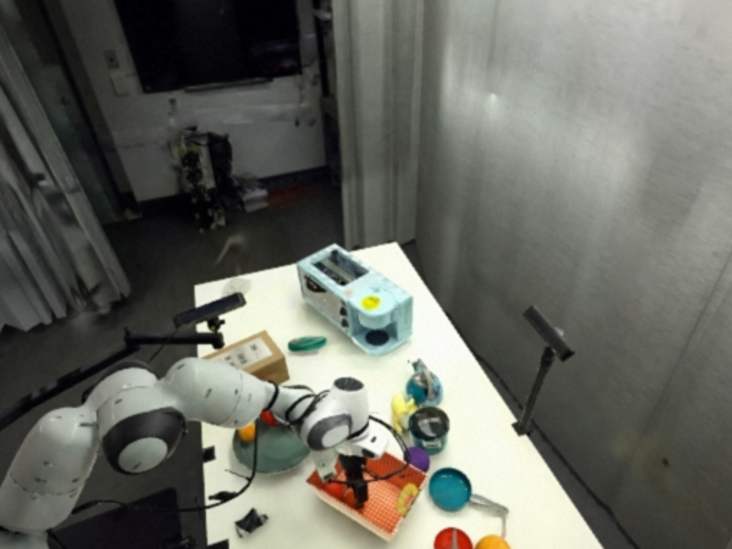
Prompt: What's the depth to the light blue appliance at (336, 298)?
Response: 1.66 m.

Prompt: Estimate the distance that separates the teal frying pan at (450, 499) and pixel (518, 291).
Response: 1.12 m.

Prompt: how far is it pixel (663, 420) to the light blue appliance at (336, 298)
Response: 1.14 m.

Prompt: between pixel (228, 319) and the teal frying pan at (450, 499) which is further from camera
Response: Pixel (228, 319).

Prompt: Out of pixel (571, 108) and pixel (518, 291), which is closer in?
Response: Pixel (571, 108).

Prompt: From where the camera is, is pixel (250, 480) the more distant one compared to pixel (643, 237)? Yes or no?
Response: No.

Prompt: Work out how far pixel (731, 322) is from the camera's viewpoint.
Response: 1.20 m.

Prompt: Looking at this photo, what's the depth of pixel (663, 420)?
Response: 1.50 m.

